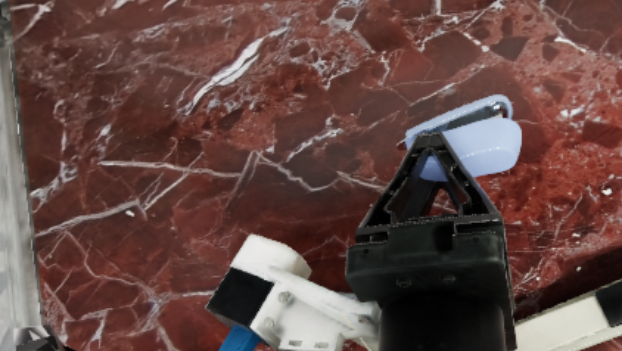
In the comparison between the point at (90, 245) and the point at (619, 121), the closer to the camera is the point at (619, 121).
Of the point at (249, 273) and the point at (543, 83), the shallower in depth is the point at (249, 273).
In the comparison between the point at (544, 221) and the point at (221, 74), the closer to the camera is the point at (544, 221).
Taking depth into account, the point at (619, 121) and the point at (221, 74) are 350 mm apart.
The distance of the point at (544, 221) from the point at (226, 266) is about 260 mm.
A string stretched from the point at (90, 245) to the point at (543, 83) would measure 414 mm.
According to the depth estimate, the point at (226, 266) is 502 mm from the camera.
